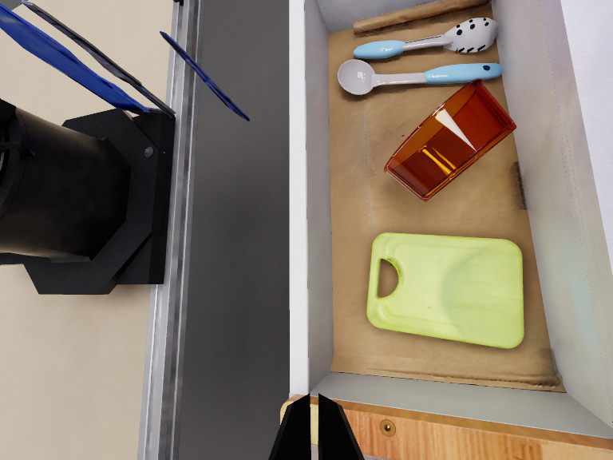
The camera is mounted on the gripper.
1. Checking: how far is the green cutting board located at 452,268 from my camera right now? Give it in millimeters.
I'd say 222 millimeters.
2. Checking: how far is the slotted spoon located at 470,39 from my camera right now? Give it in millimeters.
I'd say 258 millimeters.
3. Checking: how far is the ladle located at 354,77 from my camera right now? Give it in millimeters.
I'd say 284 millimeters.
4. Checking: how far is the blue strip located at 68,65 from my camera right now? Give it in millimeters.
I'd say 172 millimeters.
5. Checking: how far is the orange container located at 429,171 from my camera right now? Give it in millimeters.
I'd say 184 millimeters.
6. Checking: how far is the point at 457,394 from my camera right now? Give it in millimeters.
I'd say 182 millimeters.
